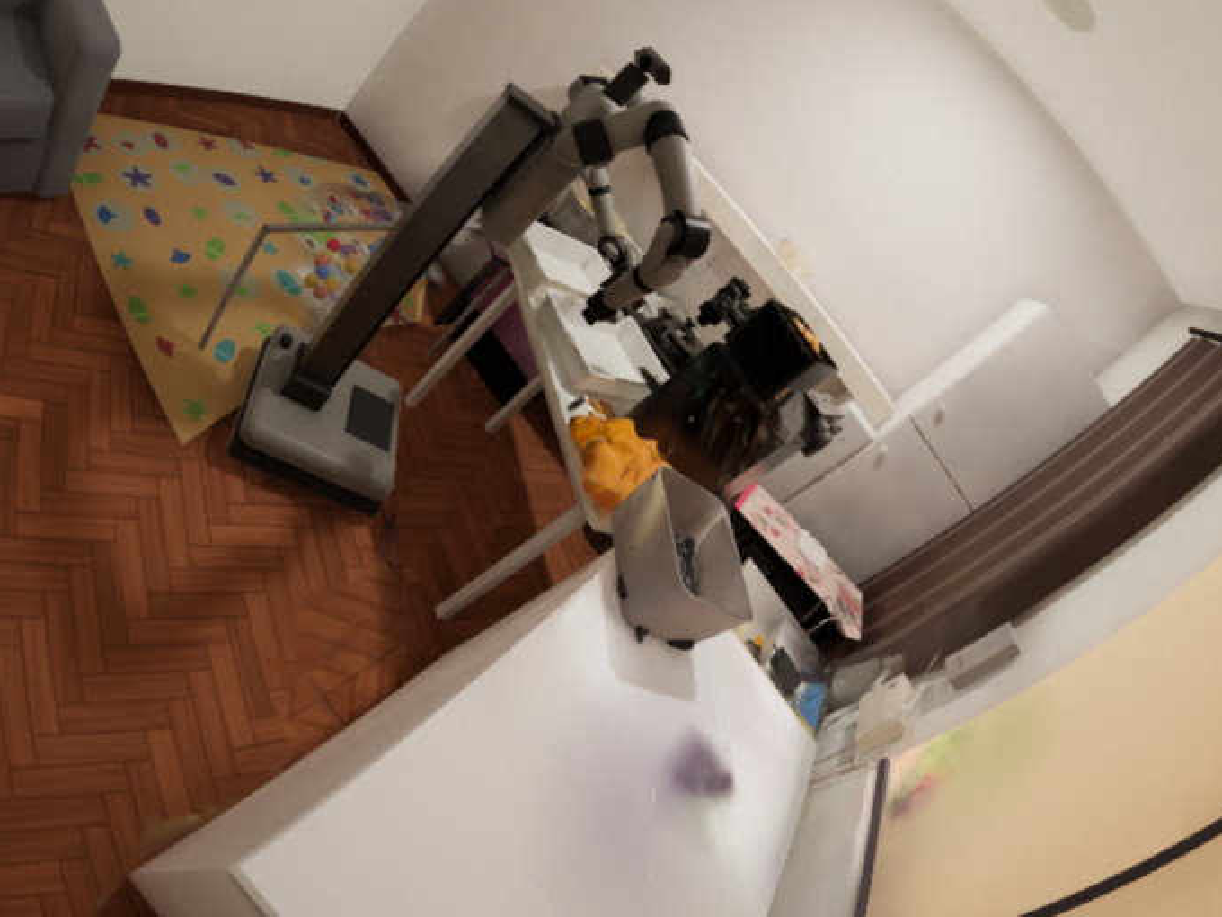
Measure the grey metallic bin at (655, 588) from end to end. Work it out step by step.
True size ≈ 33.4 cm
Edges: (652, 473), (694, 641)
Size in the image = √((694 − 652)² + (641 − 473)²) = 173 px
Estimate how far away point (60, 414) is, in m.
1.340
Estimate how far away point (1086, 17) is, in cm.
115.3
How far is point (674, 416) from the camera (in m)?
1.643
